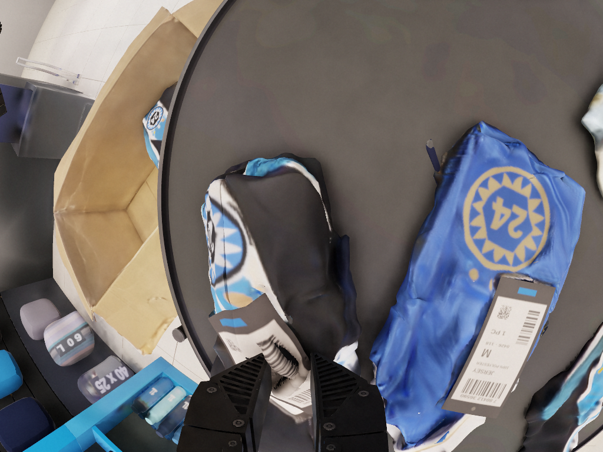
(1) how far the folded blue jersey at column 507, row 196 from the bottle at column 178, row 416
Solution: 1525 millimetres.
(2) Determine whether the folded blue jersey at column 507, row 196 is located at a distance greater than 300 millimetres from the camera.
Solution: No.
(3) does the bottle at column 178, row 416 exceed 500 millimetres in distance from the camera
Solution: Yes.
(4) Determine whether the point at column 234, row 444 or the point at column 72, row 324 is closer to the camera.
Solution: The point at column 234, row 444.
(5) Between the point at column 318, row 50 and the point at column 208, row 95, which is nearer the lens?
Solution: The point at column 318, row 50.
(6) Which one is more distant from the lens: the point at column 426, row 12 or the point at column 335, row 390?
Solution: The point at column 426, row 12.
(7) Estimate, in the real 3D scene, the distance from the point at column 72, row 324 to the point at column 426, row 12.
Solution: 2159 millimetres.
